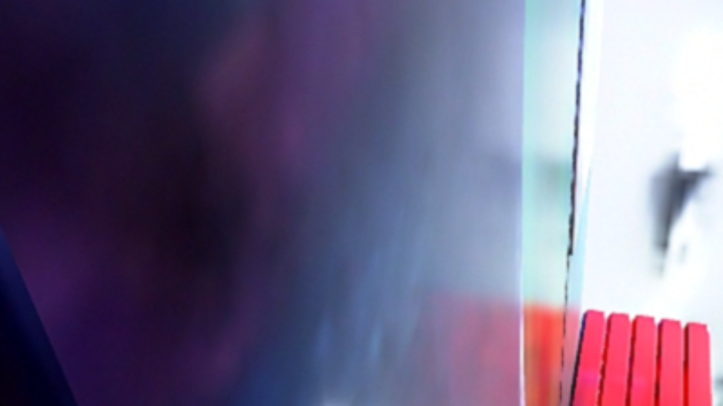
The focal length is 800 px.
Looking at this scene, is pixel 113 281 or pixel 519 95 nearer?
pixel 113 281

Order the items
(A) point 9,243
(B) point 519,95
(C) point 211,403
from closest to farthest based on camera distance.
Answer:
(A) point 9,243
(C) point 211,403
(B) point 519,95

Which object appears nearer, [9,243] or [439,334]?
[9,243]

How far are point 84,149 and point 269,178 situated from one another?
2.8 cm

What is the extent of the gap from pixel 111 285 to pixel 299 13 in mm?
36

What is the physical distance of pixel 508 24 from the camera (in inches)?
7.92

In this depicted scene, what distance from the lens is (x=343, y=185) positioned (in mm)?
98

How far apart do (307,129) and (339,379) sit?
0.120 ft

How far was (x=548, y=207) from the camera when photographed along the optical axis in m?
0.650

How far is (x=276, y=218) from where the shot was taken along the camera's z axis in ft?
0.262

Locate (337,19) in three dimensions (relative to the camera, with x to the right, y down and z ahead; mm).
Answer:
(-3, -20, 90)

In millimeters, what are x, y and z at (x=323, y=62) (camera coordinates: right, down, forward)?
(-4, -15, 87)

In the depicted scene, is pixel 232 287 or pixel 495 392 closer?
pixel 232 287

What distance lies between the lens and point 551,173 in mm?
651

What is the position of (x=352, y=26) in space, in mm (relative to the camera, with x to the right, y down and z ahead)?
(-1, -21, 94)

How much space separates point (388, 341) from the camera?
4.93 inches

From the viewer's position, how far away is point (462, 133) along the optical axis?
162mm

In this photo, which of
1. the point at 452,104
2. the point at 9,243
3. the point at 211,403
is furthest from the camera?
the point at 452,104

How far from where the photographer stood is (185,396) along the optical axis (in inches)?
2.62

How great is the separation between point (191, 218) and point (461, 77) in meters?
0.099

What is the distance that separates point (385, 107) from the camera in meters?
0.110

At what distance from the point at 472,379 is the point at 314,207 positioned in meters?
0.126
